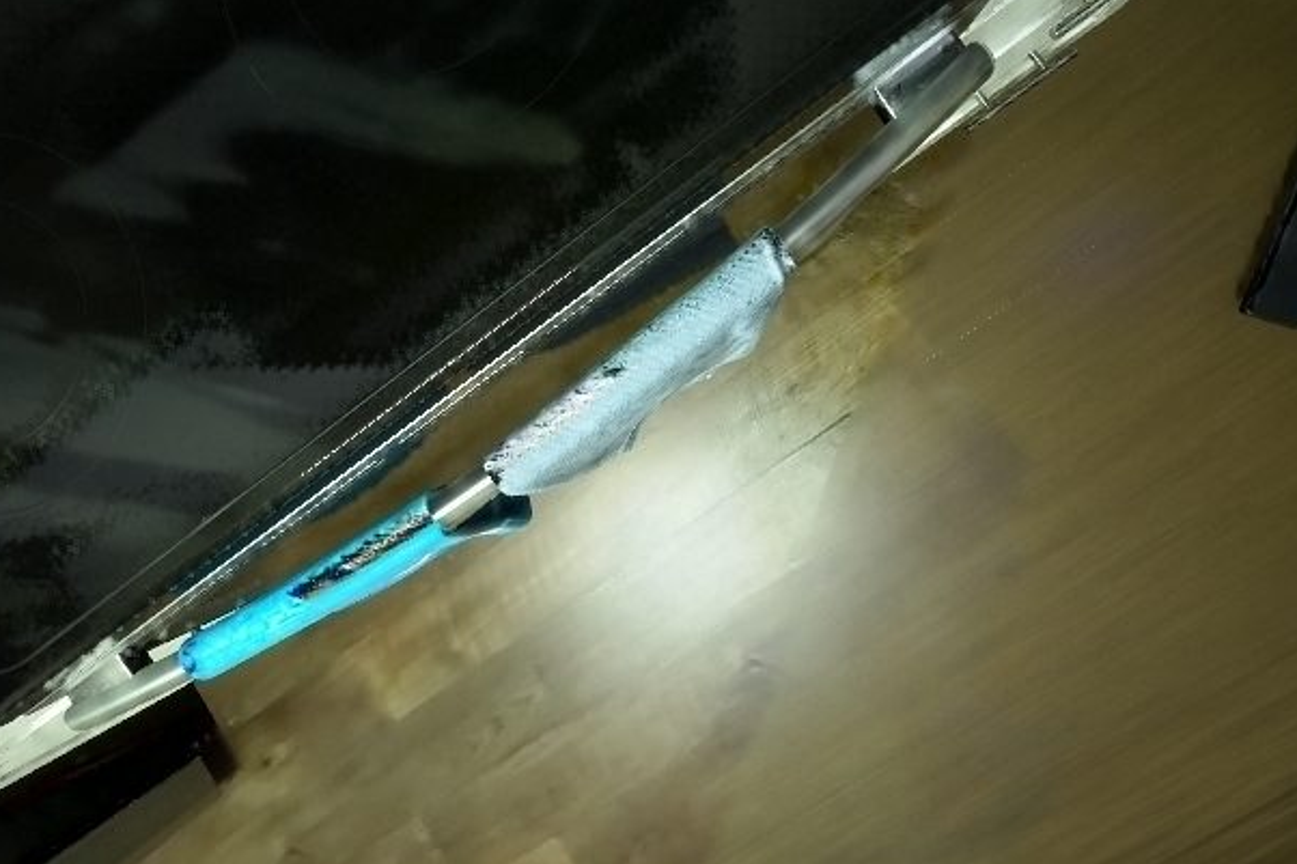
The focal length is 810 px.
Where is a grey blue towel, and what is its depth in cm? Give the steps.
Pixel: (744, 311)
Edge pixels: (506, 493), (793, 258)
Size in pixels = sqrt((793 - 506)**2 + (493 - 258)**2) = 371 px
Real size ~ 21.9 cm
Depth = focal length * real size / size in pixels = 810 * 21.9 / 371 = 47.8 cm
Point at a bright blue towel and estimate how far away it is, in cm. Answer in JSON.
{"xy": [255, 623], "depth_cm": 51.7}
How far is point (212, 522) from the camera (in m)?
0.46
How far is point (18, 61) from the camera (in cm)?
48.0
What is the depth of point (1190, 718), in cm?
117.2
